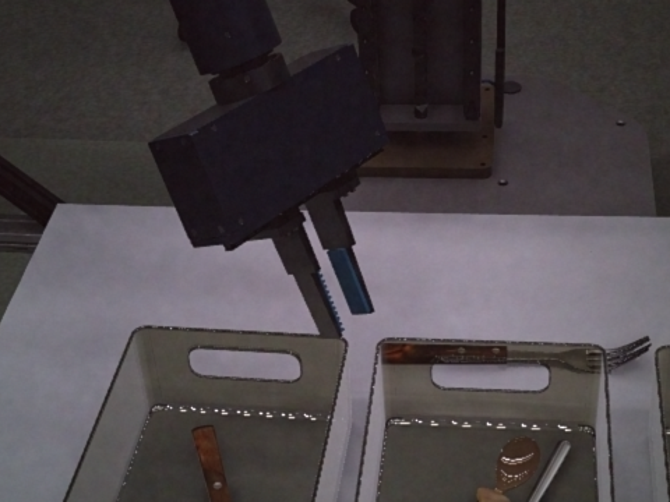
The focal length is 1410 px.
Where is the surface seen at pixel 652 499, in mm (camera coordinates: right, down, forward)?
(211, 166, 945)

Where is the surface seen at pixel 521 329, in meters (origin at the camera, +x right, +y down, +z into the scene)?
(0.144, 0.061, 1.093)

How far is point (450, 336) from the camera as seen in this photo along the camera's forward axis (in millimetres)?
1092

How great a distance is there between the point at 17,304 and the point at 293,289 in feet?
0.74

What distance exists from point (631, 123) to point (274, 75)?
3.053 feet

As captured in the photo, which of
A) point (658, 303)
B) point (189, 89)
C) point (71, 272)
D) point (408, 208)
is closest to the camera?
point (658, 303)

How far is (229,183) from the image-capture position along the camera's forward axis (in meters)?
0.86

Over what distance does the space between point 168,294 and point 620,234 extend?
1.243 feet

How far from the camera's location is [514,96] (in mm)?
1794

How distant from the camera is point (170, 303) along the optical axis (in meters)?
1.14

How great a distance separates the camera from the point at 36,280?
1176mm

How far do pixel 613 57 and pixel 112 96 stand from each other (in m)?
0.97

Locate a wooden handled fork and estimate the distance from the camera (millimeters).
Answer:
(627, 360), 1041 millimeters

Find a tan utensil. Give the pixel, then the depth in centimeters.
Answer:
(517,456), 96.6 centimeters

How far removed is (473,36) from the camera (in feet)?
5.19

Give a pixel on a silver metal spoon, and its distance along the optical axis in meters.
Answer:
(563, 445), 0.976 meters

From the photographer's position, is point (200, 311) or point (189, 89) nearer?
point (200, 311)

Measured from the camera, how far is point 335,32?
2.87 meters

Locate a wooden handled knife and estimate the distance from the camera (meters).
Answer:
[203,449], 0.986 meters

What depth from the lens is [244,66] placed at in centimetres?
88.8

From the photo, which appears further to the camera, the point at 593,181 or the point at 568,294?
the point at 593,181
